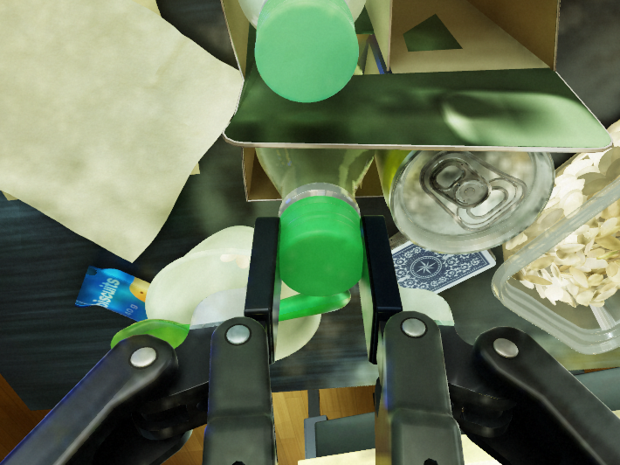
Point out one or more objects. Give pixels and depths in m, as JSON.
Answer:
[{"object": "beige napkins", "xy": [31, 57], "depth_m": 0.273}]

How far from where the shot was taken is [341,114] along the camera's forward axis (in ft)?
0.491

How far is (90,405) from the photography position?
0.310 ft

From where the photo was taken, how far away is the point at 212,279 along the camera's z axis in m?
0.385

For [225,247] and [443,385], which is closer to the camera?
[443,385]

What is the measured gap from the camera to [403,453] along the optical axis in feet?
0.275

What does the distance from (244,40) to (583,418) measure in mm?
168

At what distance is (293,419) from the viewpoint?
6.513 feet

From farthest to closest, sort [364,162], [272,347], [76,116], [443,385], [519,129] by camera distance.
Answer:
[76,116], [364,162], [519,129], [272,347], [443,385]

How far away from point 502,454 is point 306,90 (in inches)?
3.70

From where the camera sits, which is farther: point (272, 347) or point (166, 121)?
point (166, 121)

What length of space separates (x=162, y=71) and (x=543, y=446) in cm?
25.5

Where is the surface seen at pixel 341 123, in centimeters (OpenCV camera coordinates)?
(0.9, -3.2, 14.6)

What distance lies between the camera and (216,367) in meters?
0.101

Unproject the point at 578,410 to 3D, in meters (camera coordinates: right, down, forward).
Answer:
(0.049, 0.032, 0.094)

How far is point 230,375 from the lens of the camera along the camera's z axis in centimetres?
10.0

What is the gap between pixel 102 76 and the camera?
283 millimetres

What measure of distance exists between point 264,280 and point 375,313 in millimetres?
28
